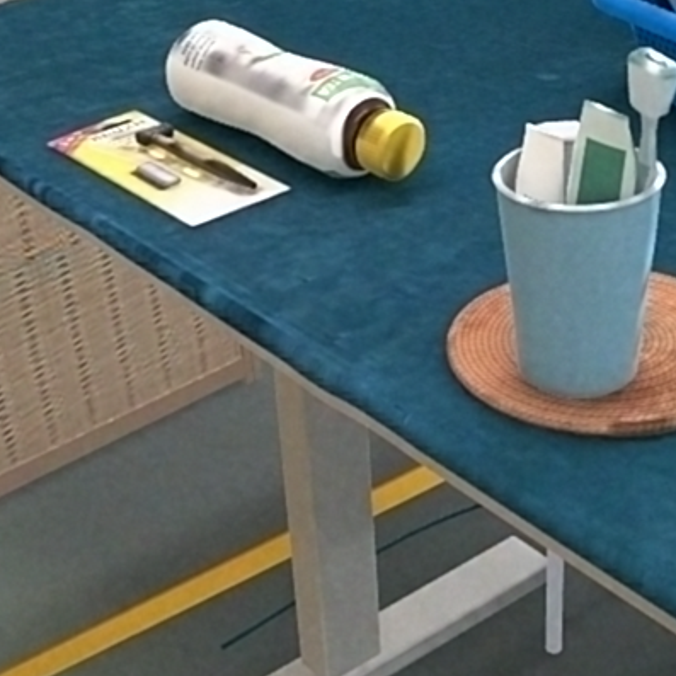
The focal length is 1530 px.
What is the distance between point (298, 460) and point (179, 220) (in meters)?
0.64

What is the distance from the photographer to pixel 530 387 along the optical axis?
2.537 feet

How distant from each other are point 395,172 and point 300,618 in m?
0.85

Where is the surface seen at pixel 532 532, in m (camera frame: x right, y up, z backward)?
(0.090, -0.090, -0.719)

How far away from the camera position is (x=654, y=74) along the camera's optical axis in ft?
2.17

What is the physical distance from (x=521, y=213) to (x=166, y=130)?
42.1 cm

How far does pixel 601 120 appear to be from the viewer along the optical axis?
685 mm

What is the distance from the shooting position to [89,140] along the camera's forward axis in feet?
3.55

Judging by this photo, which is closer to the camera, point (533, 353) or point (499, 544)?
point (533, 353)

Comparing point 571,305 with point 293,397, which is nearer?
point 571,305

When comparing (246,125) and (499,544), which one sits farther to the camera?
(499,544)

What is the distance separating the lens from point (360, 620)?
1.70 meters

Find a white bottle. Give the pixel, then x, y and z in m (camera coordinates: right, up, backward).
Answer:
(278, 80), at (-0.039, 0.168, -1.004)

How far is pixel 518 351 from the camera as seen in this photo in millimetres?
770

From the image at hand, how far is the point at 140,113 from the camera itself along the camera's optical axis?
111.9 cm

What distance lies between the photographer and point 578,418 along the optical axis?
29.46 inches

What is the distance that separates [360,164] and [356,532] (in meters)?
0.74

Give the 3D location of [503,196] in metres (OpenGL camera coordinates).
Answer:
(0.076, 0.066, -0.717)
